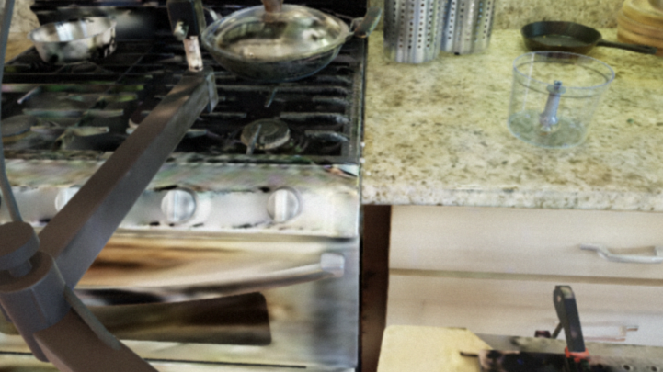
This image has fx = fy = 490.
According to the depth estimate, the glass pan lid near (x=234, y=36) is 82.9 centimeters from the camera.
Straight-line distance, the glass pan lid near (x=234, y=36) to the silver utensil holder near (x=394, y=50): 33.7 centimeters.
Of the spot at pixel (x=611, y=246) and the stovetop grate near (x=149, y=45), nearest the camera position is the spot at pixel (x=611, y=246).
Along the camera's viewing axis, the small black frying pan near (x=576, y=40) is 106.4 centimeters out.
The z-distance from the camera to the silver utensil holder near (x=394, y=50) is 99.3 centimeters.
